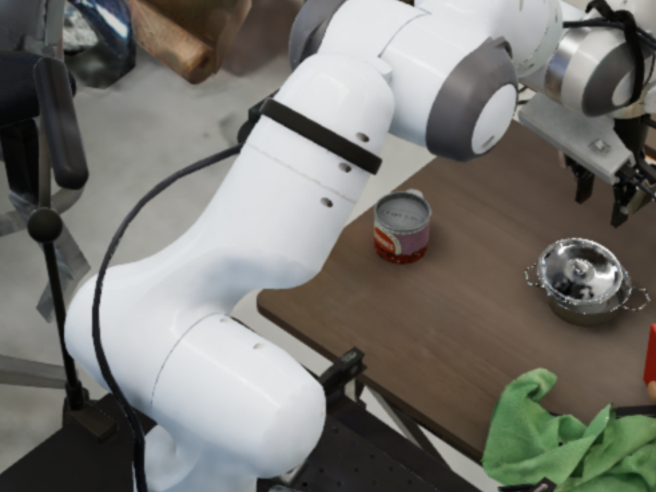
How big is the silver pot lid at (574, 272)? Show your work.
Physical size ~ 9.8 cm
Endpoints: (537, 272), (622, 272)
Size in the image = 622 - 537 = 85 px
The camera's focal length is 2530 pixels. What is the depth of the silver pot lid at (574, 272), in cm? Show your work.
Distance from the camera = focal length * physical size / size in the image = 2530 * 9.8 / 85 = 291.7 cm
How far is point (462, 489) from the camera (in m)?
2.602
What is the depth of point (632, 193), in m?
2.795
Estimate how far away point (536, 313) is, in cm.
288.4
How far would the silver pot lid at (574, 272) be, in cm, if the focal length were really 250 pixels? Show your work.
Distance from the camera = focal length * physical size / size in the image = 250 * 9.8 / 85 = 28.8 cm
